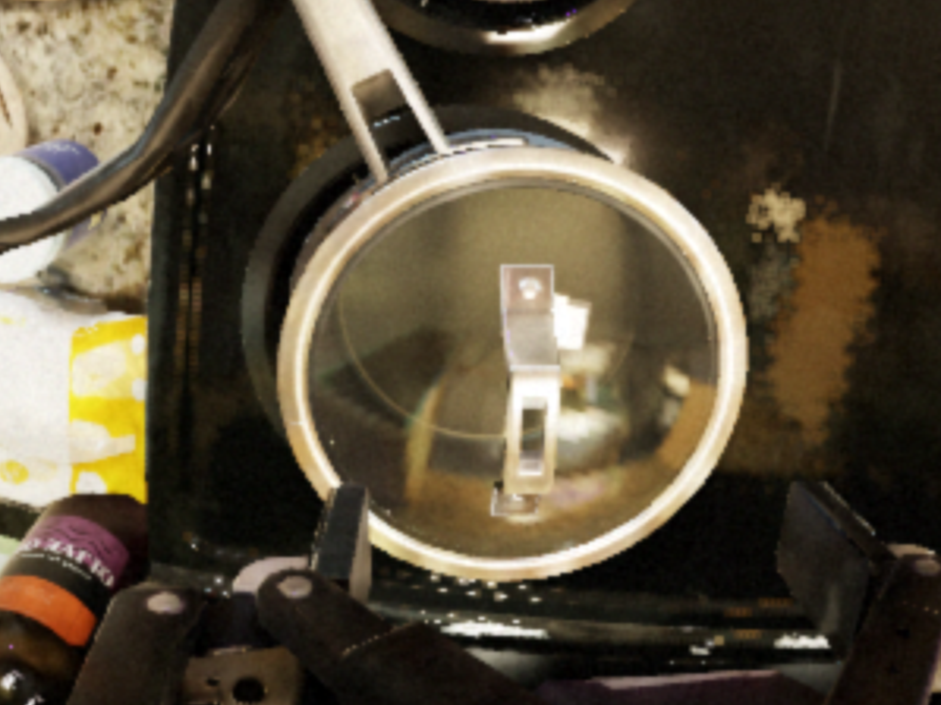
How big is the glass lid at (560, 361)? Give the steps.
Physical size ≈ 17.5 cm
Opposite edges: (277, 361), (745, 361)
Size in pixels = 745 - 277 = 468 px
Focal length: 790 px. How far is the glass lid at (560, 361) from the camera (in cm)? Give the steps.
Depth = focal length × physical size / size in pixels = 790 × 17.5 / 468 = 29.5 cm
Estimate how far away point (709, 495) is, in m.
0.456
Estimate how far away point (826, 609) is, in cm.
13.0
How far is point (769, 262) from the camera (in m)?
0.406
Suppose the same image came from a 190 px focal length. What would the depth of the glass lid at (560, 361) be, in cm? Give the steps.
Depth = focal length × physical size / size in pixels = 190 × 17.5 / 468 = 7.1 cm
